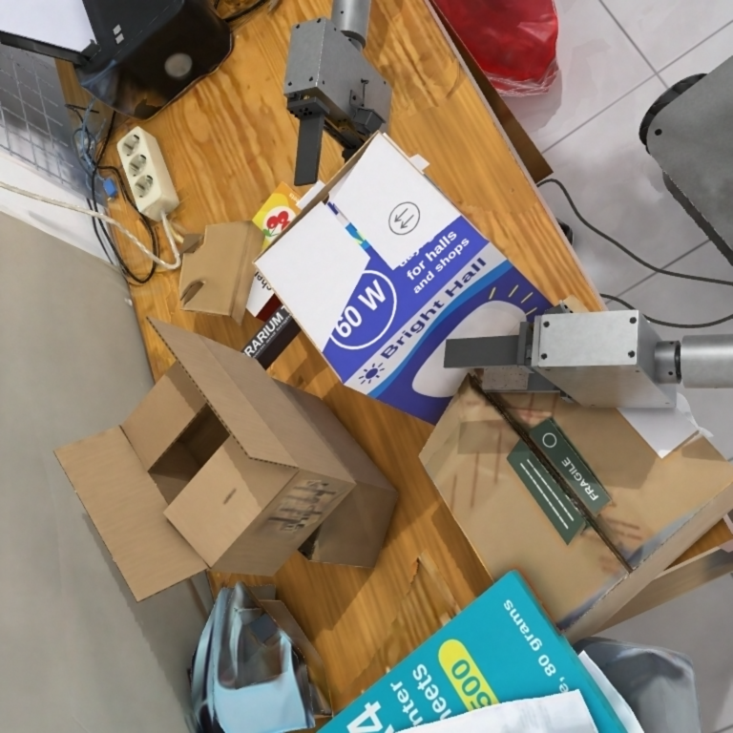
- the open brown carton @ (229, 479) distance to camera: 32.2 in.
- the cream power strip @ (139, 159) vs the brown cardboard packaging @ (203, 279) nearer: The brown cardboard packaging.
- camera range to pixel (212, 86): 53.6 in.
- distance camera to the black printer @ (149, 77): 52.7 in.
- pixel (606, 678) range from camera: 29.7 in.
- pixel (327, 713) camera distance: 38.2 in.
- pixel (607, 401) distance from lens: 30.3 in.
